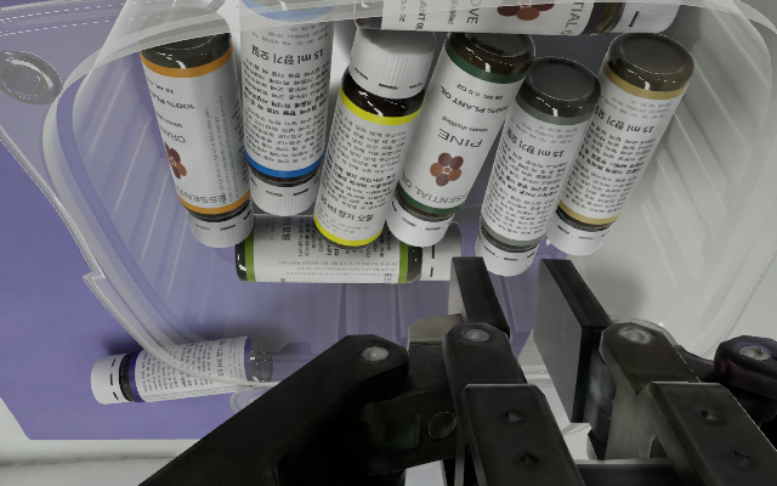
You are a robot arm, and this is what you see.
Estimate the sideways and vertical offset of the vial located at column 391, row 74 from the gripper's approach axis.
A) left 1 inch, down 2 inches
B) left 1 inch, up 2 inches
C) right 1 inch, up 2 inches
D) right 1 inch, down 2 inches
B) left 1 inch, up 2 inches
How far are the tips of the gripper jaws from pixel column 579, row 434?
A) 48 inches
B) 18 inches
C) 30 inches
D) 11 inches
D) 11 inches
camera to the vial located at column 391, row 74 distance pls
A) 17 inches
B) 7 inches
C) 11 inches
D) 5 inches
B) 7 inches
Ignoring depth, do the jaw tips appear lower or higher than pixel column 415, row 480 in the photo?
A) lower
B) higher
B) higher
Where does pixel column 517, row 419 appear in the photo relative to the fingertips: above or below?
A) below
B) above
A) below
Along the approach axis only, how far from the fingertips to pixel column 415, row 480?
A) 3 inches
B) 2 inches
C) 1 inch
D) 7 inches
D) 7 inches
